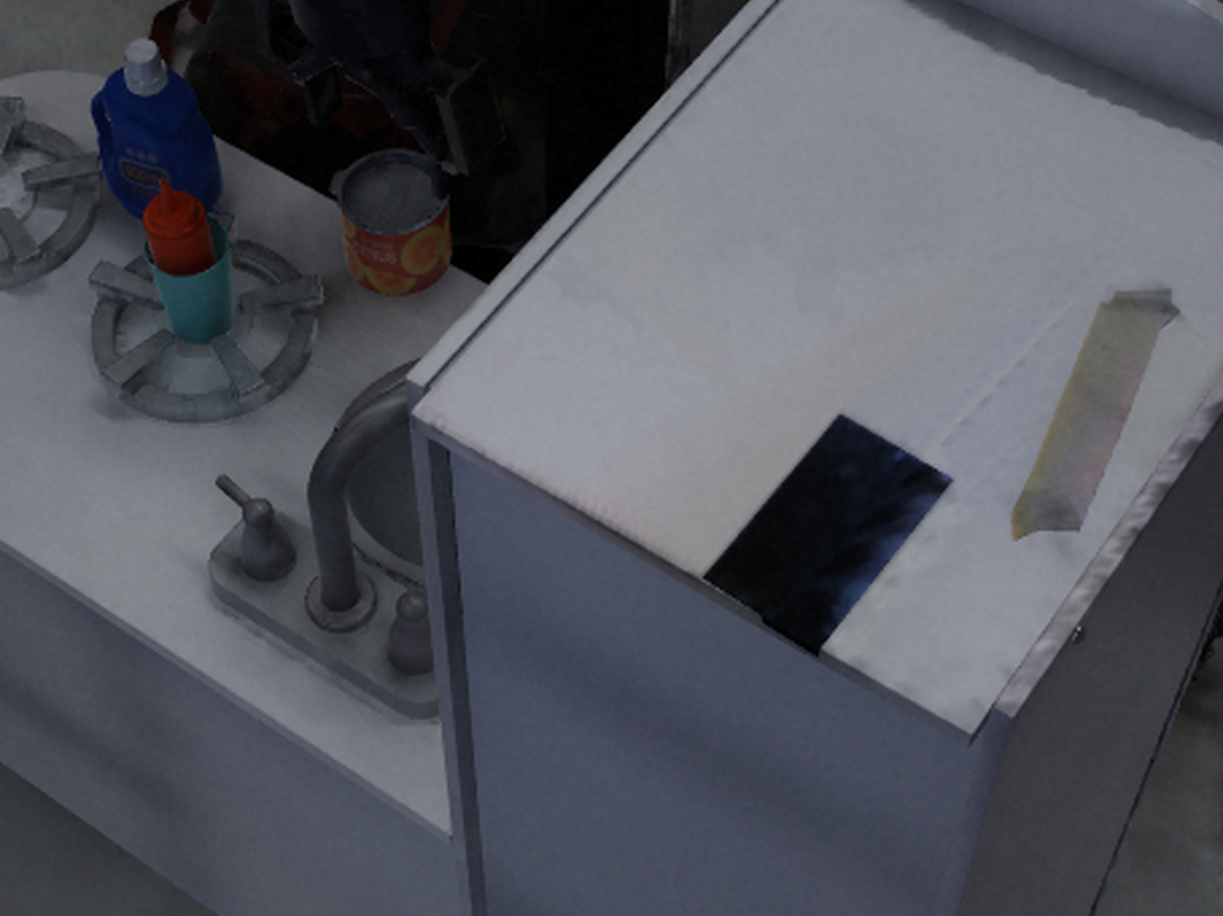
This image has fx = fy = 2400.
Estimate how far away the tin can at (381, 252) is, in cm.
143.1
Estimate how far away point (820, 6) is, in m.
1.007
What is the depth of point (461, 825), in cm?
119.2
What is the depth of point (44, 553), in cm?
132.2
